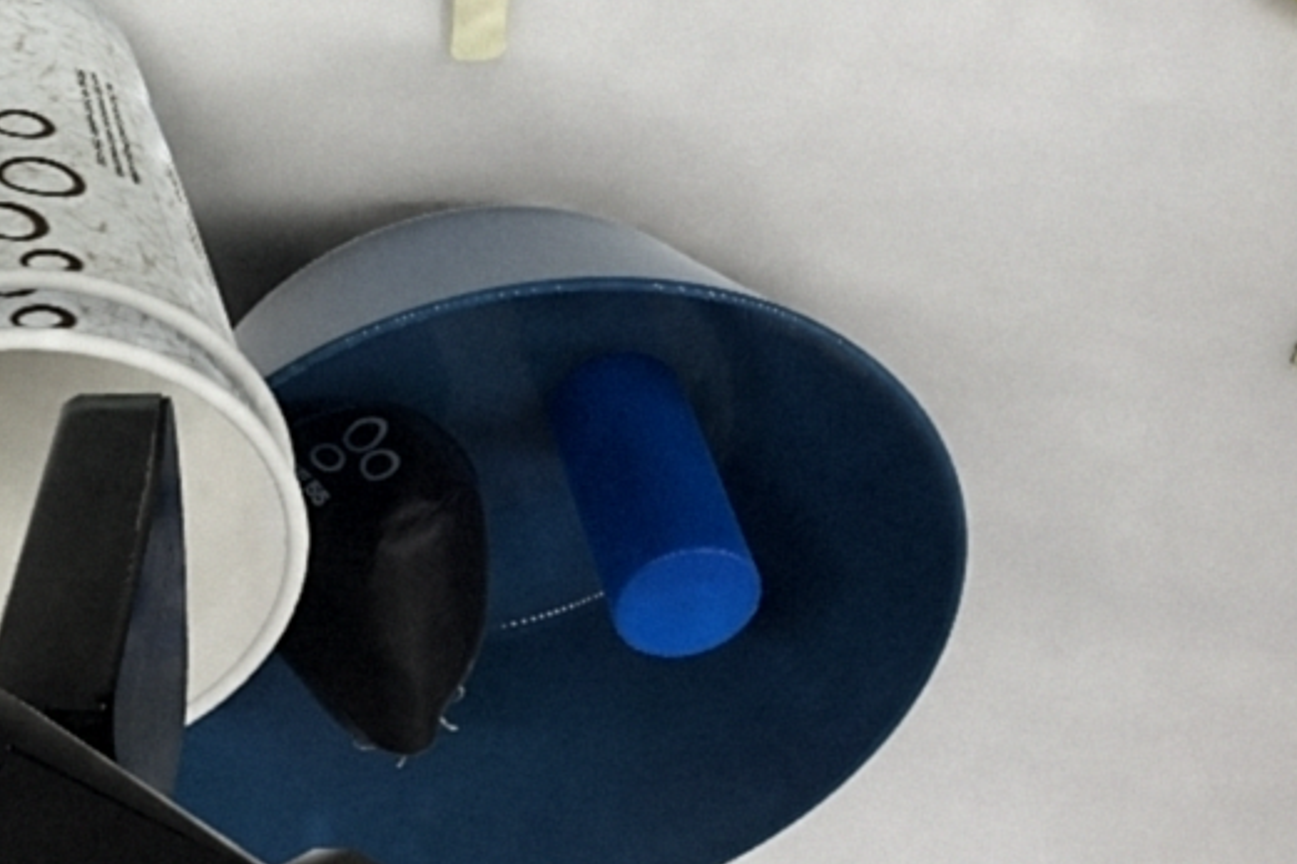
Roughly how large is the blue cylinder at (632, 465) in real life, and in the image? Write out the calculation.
Actual size ≈ 6.7 cm
Edge pixels: (590, 358), (706, 649)
Apparent size = √((706 - 590)² + (649 - 358)²) = 313 px
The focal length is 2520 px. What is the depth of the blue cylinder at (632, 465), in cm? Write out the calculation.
Distance from the camera = focal length · actual size / apparent size = 2520 · 6.7 / 313 = 53.9 cm
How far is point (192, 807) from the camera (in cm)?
51.7
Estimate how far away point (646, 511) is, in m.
0.49
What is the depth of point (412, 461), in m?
0.50
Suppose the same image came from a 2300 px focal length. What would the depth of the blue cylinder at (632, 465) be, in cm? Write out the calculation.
Distance from the camera = focal length · actual size / apparent size = 2300 · 6.7 / 313 = 49.2 cm
